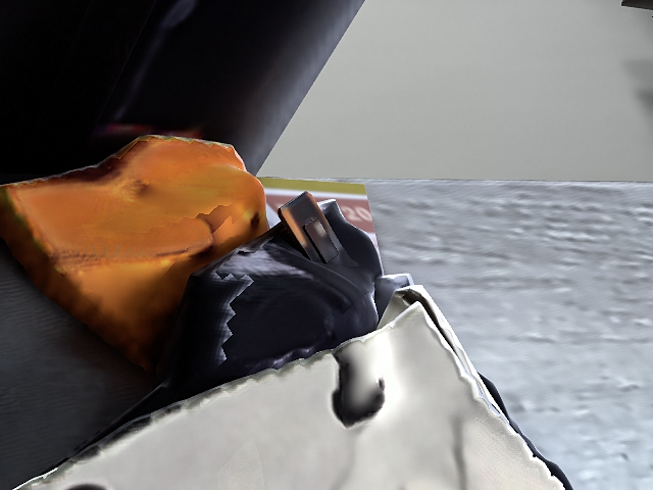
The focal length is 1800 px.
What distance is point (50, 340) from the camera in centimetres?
85.1

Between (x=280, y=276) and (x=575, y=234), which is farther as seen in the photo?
(x=575, y=234)

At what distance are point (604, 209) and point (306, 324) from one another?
0.946 feet

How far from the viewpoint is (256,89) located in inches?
35.18

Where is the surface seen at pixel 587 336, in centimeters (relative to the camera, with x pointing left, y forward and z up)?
(-14.2, 98.3, -5.0)

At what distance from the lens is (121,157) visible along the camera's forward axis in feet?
2.870

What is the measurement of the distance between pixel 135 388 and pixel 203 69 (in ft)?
0.513

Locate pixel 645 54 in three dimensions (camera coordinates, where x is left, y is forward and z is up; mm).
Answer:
(-516, 2908, 308)

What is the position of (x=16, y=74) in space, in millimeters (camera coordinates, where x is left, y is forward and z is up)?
(160, 932, 89)

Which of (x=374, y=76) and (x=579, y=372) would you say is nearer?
(x=579, y=372)

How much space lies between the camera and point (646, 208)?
3.458 ft

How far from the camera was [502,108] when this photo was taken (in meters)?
2.714

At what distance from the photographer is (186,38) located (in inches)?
33.17

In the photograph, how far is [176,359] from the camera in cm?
80.2

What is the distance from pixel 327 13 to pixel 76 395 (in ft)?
0.706

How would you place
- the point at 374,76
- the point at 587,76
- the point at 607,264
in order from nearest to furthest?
the point at 607,264 < the point at 374,76 < the point at 587,76

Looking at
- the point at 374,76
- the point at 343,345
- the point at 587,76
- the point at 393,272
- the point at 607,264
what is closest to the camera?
the point at 343,345

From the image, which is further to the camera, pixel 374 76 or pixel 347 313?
pixel 374 76

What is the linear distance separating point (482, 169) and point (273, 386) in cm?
185.8

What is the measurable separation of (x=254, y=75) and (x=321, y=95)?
1.709 metres

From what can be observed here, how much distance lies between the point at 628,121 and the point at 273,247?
2.026 metres

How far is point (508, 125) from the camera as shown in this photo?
2.700 metres

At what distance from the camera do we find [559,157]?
2.705 meters
